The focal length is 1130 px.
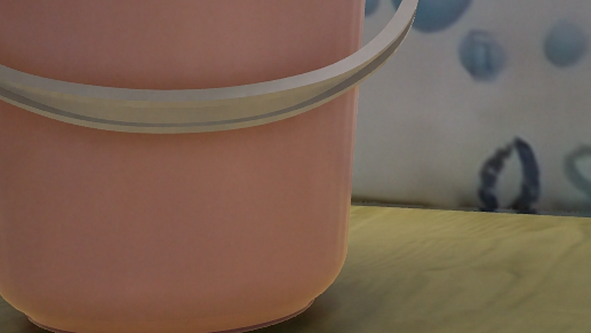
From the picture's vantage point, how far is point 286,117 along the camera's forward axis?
0.431m

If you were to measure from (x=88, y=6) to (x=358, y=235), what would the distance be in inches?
11.98

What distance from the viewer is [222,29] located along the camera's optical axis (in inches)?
16.57

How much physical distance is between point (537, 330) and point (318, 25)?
15.3 cm

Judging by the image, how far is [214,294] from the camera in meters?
0.441

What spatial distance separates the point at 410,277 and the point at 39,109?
8.83 inches

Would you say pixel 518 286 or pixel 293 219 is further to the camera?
pixel 518 286

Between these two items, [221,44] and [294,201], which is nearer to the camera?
[221,44]

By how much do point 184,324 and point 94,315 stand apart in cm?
3.5

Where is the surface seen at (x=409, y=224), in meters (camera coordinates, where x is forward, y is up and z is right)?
(0.709, -0.037, 0.072)

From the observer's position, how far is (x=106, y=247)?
434 mm

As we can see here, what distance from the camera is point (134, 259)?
434mm

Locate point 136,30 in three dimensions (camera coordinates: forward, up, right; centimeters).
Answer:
(41.5, 5.0, -5.8)

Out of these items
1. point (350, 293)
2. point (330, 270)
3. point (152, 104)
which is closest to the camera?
point (152, 104)

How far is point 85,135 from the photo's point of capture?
42.6 centimetres

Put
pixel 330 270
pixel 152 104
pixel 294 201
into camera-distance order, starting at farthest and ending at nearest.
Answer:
pixel 330 270 > pixel 294 201 > pixel 152 104

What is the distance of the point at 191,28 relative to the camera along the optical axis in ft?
1.370

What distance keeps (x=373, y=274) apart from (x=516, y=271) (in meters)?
0.072

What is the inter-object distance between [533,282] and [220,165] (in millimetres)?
192

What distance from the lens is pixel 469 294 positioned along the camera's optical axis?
523 millimetres

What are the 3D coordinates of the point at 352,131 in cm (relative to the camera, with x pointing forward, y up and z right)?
(48.9, 1.5, 2.5)

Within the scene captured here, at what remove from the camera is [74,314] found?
1.469ft
